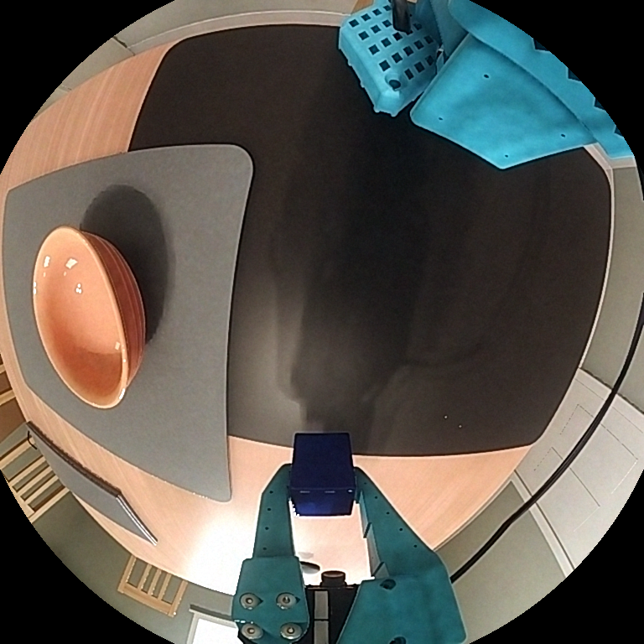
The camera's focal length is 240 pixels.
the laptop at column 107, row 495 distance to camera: 201 mm
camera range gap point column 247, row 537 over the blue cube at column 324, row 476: 127 mm
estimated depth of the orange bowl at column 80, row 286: 106 mm
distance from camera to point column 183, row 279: 118 mm
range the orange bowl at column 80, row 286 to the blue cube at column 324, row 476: 188 mm
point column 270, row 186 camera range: 106 mm
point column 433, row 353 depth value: 132 mm
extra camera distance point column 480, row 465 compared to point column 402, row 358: 38 mm
